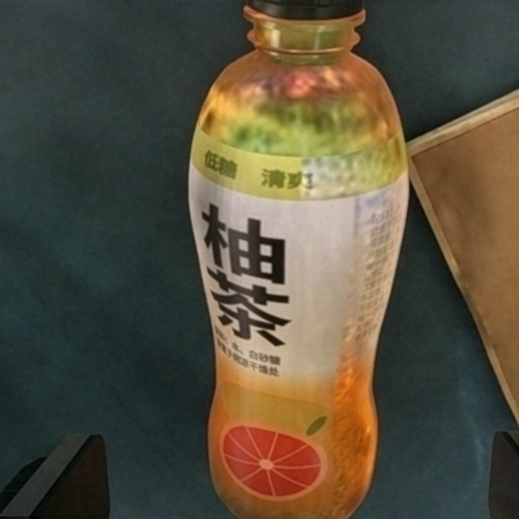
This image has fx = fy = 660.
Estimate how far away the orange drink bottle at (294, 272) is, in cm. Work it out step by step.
Physical span ≈ 5.9 cm
Endpoints: (201, 270), (393, 276)
Span in the image = √((393 − 201)² + (276 − 270)²) = 192 px
Distance from the camera = focal length × physical span ÷ span in the image = 660 × 5.9 ÷ 192 = 20.3 cm
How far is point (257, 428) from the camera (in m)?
0.229
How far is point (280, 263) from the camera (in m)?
0.182
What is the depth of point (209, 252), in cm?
19.4
